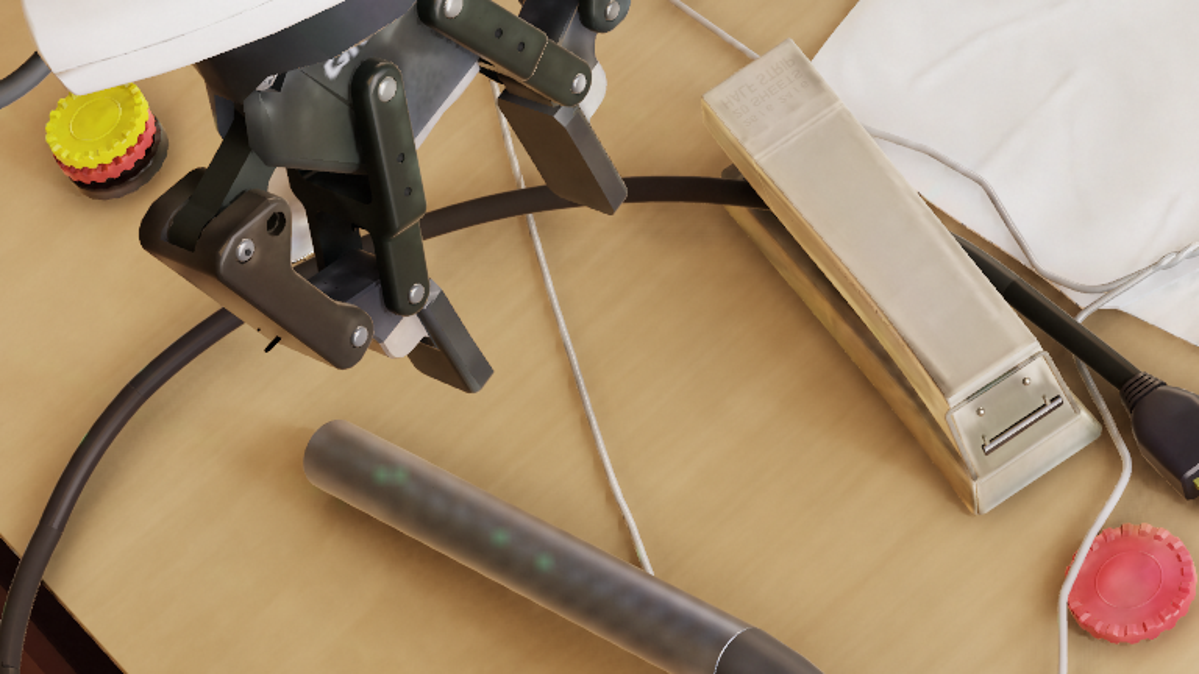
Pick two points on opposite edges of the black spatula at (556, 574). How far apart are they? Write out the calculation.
Real size ≈ 2.0 cm
Edges: (541, 606), (576, 536)
Size in the image = √((576 − 541)² + (606 − 536)²) = 78 px
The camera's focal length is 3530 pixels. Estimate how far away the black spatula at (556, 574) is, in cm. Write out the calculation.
Distance from the camera = focal length × real size ÷ size in the image = 3530 × 2.0 ÷ 78 = 90.5 cm
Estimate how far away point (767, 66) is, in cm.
92.8
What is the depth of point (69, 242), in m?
1.050
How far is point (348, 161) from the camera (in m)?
0.787
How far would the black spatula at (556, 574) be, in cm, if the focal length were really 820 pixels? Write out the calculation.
Distance from the camera = focal length × real size ÷ size in the image = 820 × 2.0 ÷ 78 = 21.0 cm
